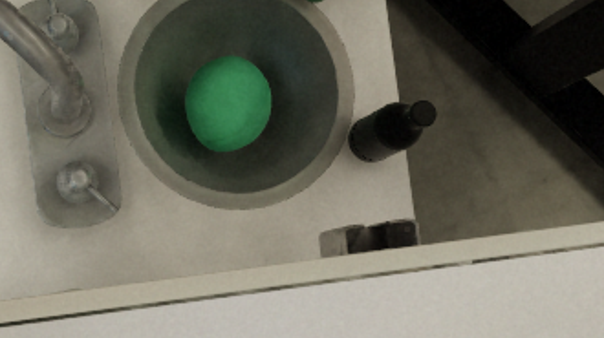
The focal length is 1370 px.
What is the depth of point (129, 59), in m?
0.939
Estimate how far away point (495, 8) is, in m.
1.809
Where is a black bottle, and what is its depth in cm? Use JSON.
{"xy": [385, 126], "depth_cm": 87.9}
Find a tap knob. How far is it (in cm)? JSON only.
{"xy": [85, 179], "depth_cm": 86.8}
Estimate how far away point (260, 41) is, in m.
0.999
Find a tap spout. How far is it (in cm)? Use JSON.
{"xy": [13, 24], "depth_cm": 77.0}
